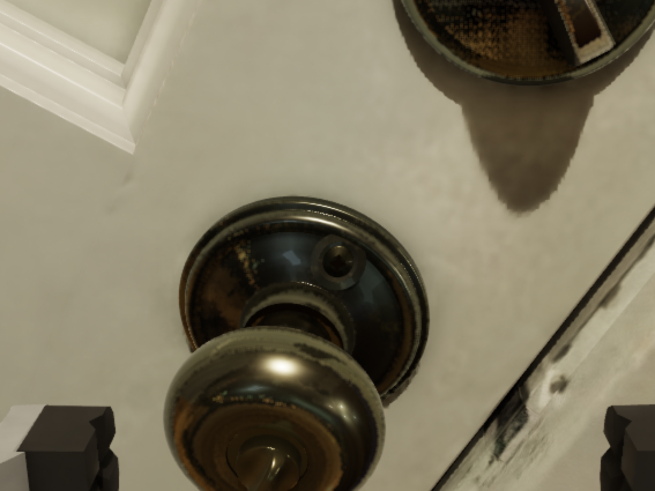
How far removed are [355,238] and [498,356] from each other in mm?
55

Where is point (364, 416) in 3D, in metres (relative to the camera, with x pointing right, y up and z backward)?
(0.008, -0.038, -0.222)

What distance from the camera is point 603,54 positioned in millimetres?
222

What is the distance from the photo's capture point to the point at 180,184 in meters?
0.263

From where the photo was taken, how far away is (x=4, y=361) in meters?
0.300

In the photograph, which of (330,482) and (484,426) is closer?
(330,482)

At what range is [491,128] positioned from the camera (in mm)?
243

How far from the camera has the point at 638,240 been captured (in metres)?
0.257

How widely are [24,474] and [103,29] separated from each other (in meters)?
0.153

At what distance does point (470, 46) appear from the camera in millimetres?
225

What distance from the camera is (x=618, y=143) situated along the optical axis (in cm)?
23.9

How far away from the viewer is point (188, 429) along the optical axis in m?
0.223

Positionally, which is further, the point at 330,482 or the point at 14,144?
the point at 14,144

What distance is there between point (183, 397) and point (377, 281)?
62mm

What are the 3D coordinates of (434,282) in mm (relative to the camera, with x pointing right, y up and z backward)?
(29, -10, -265)

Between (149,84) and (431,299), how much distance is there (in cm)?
9.2

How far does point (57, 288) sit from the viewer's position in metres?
0.284

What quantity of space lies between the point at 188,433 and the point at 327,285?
0.181ft

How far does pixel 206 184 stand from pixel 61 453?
13.0cm

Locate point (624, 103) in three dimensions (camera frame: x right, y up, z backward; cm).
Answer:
(7.0, 3.3, -23.5)

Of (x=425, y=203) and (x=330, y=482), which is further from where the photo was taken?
(x=425, y=203)

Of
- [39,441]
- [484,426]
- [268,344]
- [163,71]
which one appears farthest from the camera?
[484,426]

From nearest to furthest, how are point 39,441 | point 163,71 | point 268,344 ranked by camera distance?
point 39,441
point 268,344
point 163,71
